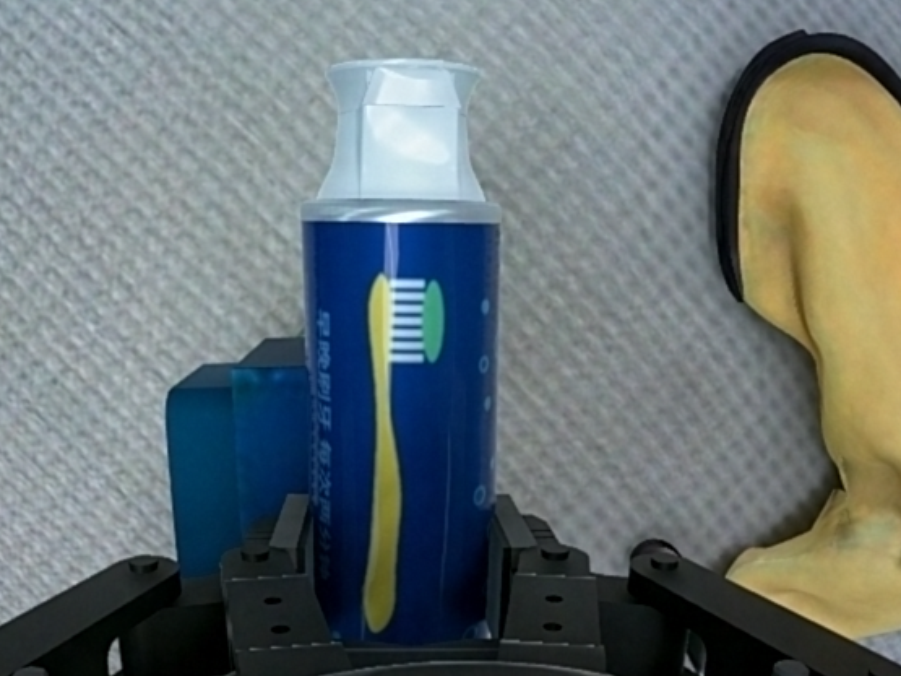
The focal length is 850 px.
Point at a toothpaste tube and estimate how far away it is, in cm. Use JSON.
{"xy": [383, 398], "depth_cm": 14.9}
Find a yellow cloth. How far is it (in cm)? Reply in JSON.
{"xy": [875, 259], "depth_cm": 29.2}
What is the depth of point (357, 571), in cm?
15.8
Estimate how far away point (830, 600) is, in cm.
29.8
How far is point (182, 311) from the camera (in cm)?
32.8
